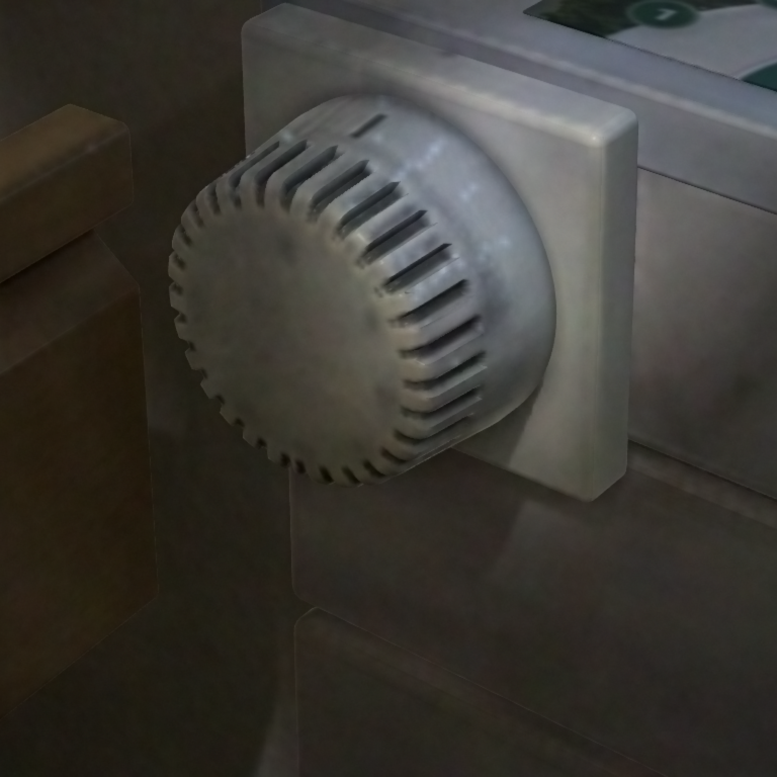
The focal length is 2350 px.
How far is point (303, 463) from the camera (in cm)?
41.1
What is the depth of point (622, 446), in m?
0.424
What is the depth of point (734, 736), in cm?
44.2
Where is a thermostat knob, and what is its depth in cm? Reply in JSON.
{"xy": [423, 304], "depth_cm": 38.1}
